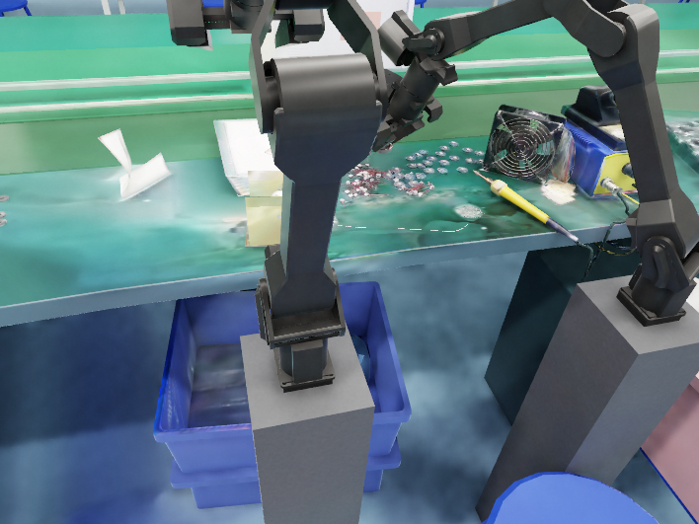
Quick one: the blue bin located at (222, 488) or the yellow soldering iron located at (503, 187), which is farther out from the camera?
a: the blue bin
b: the yellow soldering iron
a
Measure the yellow soldering iron located at (503, 187) to the blue bin located at (222, 488), straight line.
a: 520 mm
b: 894 mm
b
In this picture, how far from the camera is the black fume extractor fan located at (520, 146)?
a: 1445 mm
b: 651 mm
c: 437 mm
d: 969 mm
d
Estimate the real-world distance between point (432, 340) and the black fume extractor fan located at (520, 146).
a: 837 mm
b: 432 mm
a
how far away is point (609, 369) from point (22, 208)
a: 363 mm
b: 587 mm
c: 950 mm
c
Which is closer to where the photo was taken from, point (432, 340) or point (271, 366)?
a: point (271, 366)
b: point (432, 340)
a
Along the viewing direction, how far away is point (672, 30)?
a: 19073 mm
b: 1893 mm
c: 4088 mm
d: 8831 mm
b
